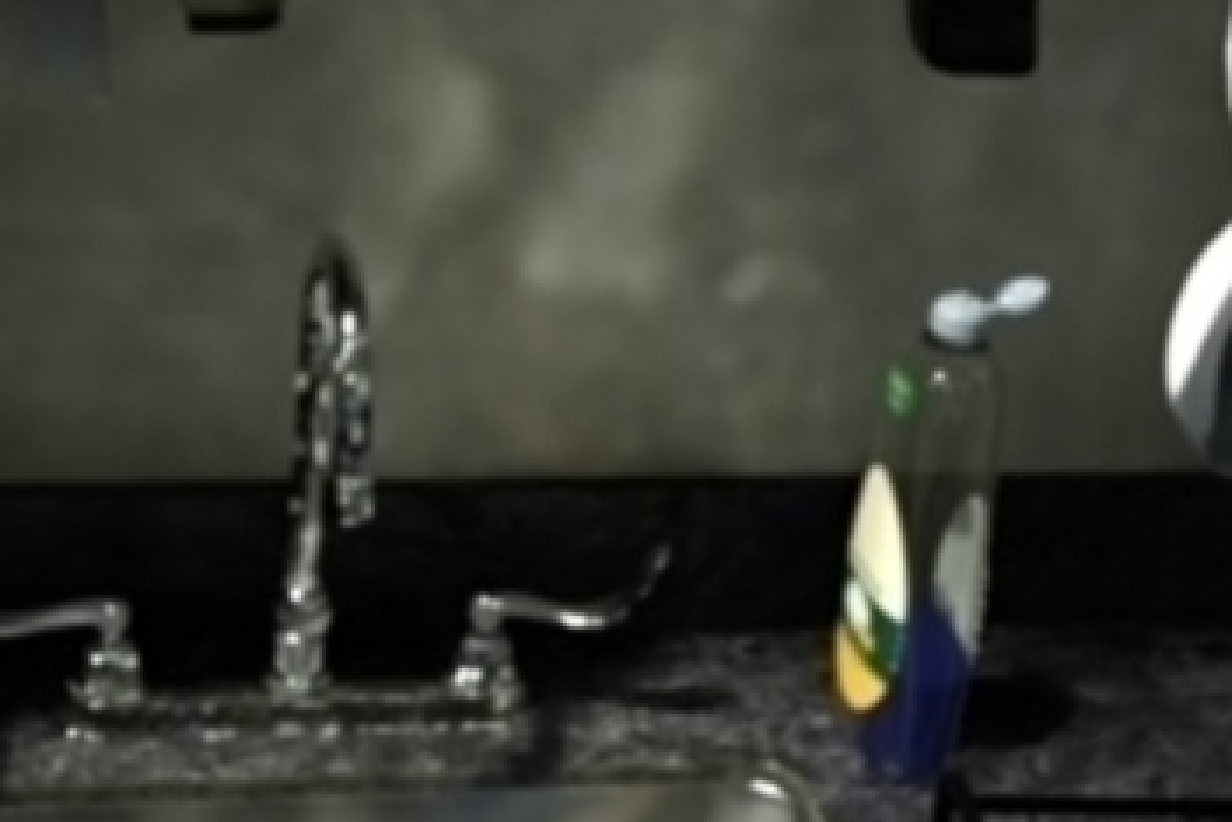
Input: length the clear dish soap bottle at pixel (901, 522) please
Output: approximately 0.24 metres
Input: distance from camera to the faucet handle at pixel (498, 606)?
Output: approximately 1.46 metres
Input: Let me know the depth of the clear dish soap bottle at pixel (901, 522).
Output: approximately 1.41 metres
